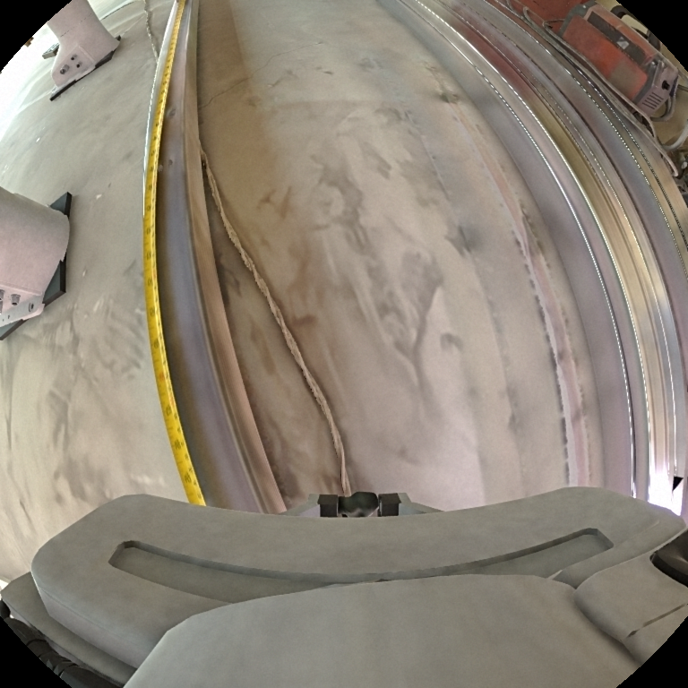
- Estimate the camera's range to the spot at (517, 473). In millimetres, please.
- 266 millimetres from the camera.
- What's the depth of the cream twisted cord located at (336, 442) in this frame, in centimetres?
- Depth: 25.6 centimetres.
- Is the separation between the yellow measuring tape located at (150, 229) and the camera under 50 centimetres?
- yep
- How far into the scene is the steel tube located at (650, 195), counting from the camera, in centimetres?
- Roughly 27.1 centimetres from the viewpoint.
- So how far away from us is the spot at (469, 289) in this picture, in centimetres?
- 28.5 centimetres.
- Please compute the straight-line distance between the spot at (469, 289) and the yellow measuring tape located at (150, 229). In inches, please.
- It's about 12.1 inches.
